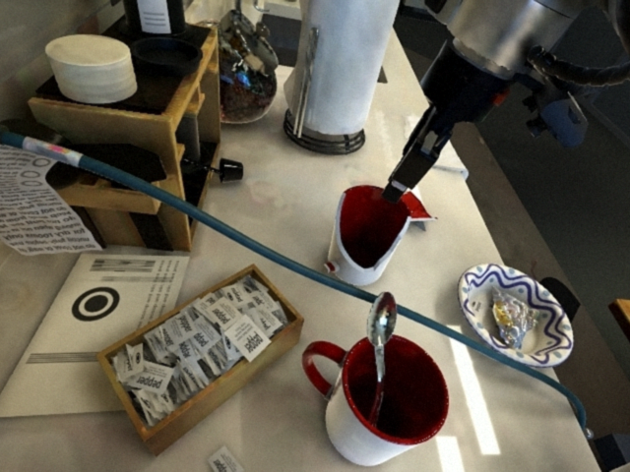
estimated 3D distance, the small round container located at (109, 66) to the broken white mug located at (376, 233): 35.9 cm
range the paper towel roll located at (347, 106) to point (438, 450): 50.9 cm
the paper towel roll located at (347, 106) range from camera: 59.9 cm
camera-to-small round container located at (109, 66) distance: 30.3 cm
